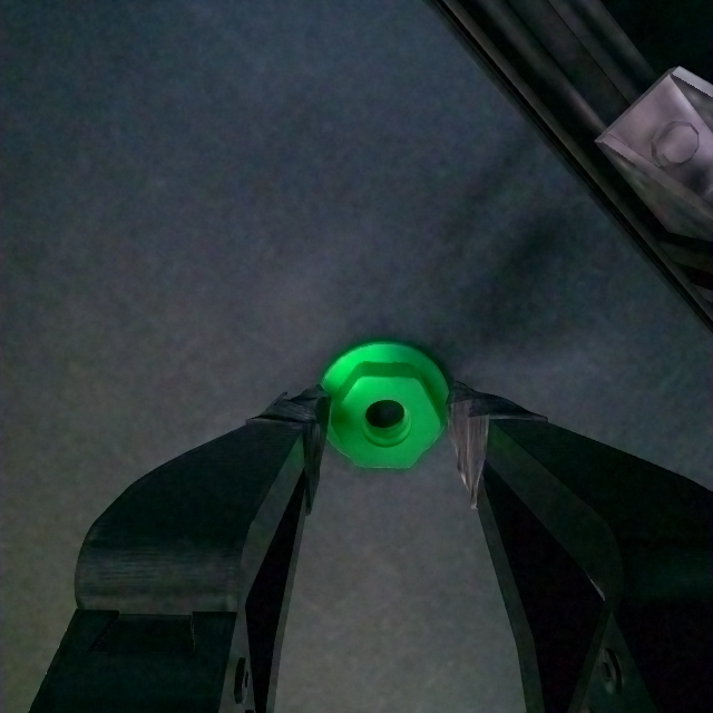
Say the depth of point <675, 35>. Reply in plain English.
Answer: I'd say 0.125m.
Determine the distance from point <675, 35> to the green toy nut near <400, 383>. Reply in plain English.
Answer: About 0.094m apart.
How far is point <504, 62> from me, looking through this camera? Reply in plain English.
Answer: It's 0.118m away.
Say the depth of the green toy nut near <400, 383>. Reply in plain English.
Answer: Depth: 0.140m.
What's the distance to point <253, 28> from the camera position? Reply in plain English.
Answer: 0.130m.
